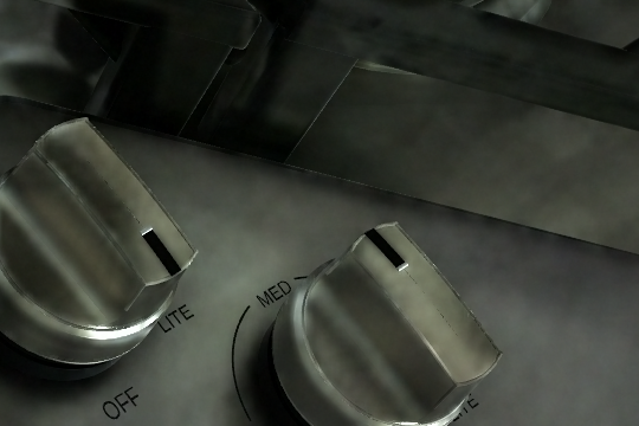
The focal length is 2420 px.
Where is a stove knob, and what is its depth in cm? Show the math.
Position in the image: (350, 365)
Endpoints: (299, 412), (454, 288)
Size in the image = sqrt((454 - 299)^2 + (412 - 288)^2) = 198 px
Actual size: about 4.1 cm
Distance = focal length * actual size / size in the image = 2420 * 4.1 / 198 = 50.1 cm
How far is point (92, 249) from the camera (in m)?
0.466
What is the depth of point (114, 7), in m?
0.518
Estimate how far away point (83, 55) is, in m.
0.581
